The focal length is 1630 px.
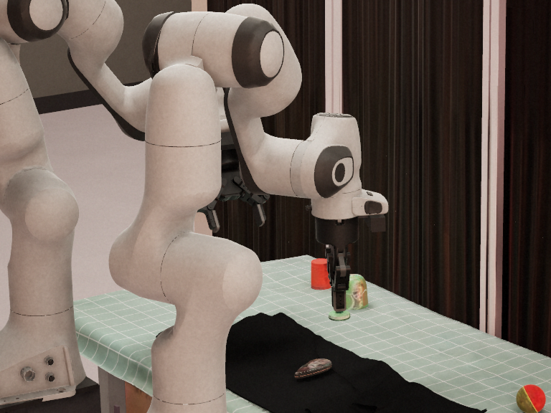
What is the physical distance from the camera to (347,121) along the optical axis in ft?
8.99

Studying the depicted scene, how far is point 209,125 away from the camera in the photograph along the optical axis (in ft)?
7.60

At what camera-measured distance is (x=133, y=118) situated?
3000 millimetres

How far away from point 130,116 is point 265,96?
1.812ft

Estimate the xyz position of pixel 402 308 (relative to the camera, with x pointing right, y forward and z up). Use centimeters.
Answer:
(25.1, 323.0, -20.3)

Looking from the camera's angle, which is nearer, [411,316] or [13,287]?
[13,287]

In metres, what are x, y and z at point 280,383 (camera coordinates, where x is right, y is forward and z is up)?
(0.009, 2.847, -0.309)

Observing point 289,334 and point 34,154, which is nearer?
point 34,154

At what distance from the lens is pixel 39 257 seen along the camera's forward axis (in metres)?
2.76

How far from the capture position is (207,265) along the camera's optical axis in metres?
2.32

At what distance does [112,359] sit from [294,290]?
46.4 cm

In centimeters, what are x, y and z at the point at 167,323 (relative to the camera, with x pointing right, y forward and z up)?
(-21.1, 317.6, -22.8)

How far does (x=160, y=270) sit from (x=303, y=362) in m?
0.65

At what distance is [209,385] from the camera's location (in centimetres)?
240.6

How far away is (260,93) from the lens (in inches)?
98.49

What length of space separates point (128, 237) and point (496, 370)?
825mm

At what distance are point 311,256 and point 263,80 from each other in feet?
4.19

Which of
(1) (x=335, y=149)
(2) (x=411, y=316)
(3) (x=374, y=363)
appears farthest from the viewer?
(2) (x=411, y=316)

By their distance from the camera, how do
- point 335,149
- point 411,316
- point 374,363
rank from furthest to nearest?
1. point 411,316
2. point 374,363
3. point 335,149

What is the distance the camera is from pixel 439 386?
2.83 meters

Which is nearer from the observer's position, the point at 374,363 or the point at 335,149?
the point at 335,149

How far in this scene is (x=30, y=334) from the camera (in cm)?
280.6

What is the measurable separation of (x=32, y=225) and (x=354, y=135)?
561 millimetres
